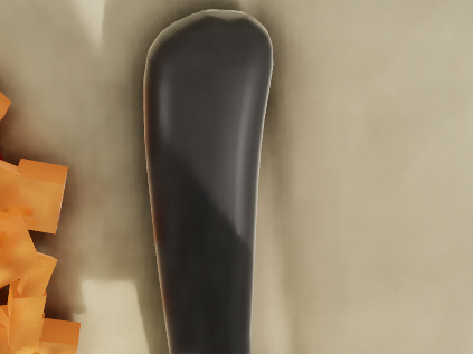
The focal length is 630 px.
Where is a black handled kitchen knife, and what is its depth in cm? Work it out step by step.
Pixel: (213, 128)
Endpoints: (149, 201), (257, 200)
Span in the image = √((257 − 149)² + (201 − 200)²) = 108 px
Physical span ≈ 1.6 cm
Distance = focal length × physical span ÷ span in the image = 630 × 1.6 ÷ 108 = 9.3 cm
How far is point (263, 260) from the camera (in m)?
0.115
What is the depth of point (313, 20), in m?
0.096
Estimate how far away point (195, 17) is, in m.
0.085
